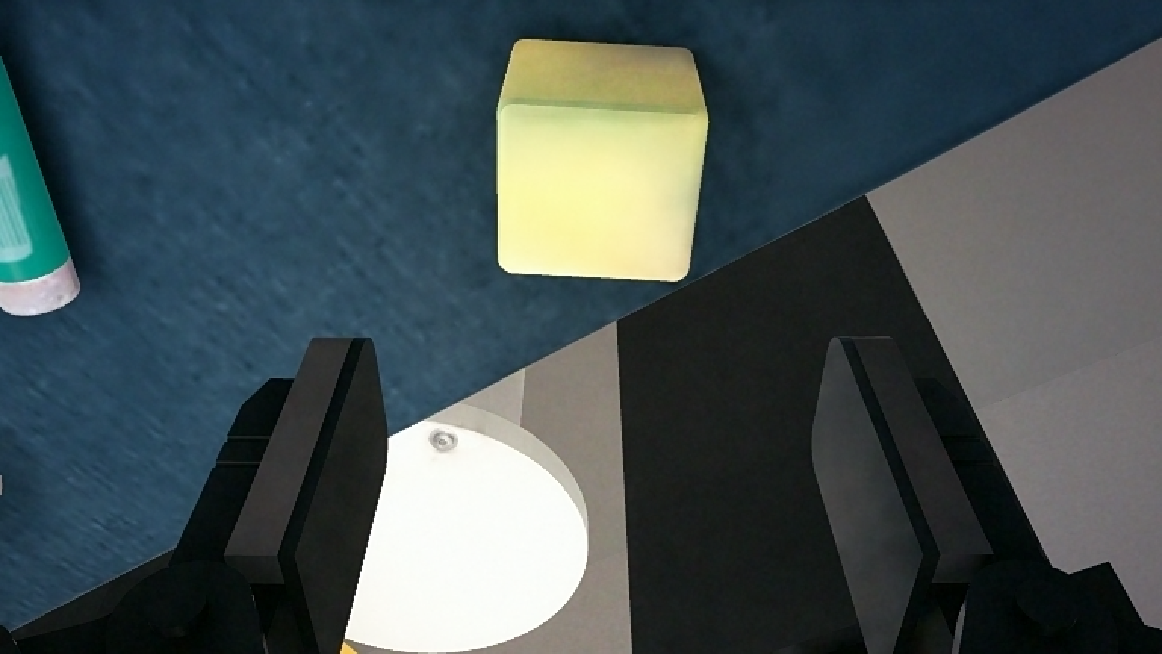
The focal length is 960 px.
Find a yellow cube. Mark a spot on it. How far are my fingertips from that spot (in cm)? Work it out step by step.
Where the fingertips would meet: at (600, 402), depth ≈ 12.4 cm
Yellow cube: at (590, 193), depth ≈ 16.8 cm
Forward = object depth - fingertip depth = 16.8 - 12.4 = 4.4 cm
Right of the fingertips ≈ -0.1 cm
Down from the fingertips ≈ -3.3 cm
Total distance = √(forward² + right² + down²) = √(4.4² + (-0.1)² + (-3.3)²) = 5.5 cm
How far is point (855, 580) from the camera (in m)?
0.110
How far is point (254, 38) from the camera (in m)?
0.190
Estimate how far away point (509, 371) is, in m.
0.240
